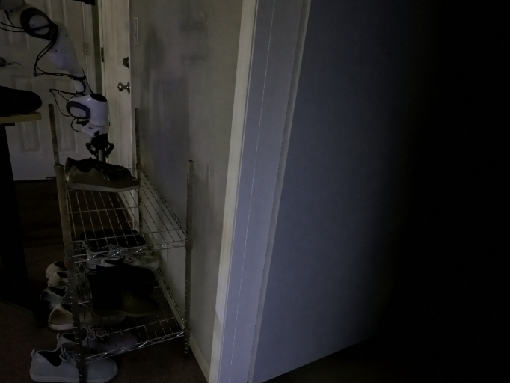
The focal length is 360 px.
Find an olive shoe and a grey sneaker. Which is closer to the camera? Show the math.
Olive shoe: at (117, 304), depth ≈ 152.3 cm
Grey sneaker: at (63, 361), depth ≈ 136.0 cm
Compare the depths: 136.0 < 152.3
Closer to the camera: grey sneaker
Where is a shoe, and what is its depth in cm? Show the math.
Pixel: (84, 175)
Edges: (103, 191), (104, 166)
Size in the image = √((104 - 103)² + (191 - 166)²) = 25 px
Actual size ≈ 11.0 cm
Distance = focal length × actual size / size in the image = 360 × 11.0 / 25 = 158.4 cm
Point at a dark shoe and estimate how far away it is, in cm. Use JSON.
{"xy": [18, 105], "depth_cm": 126.8}
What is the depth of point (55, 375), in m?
1.367
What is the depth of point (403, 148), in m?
1.363
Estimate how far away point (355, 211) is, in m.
1.367
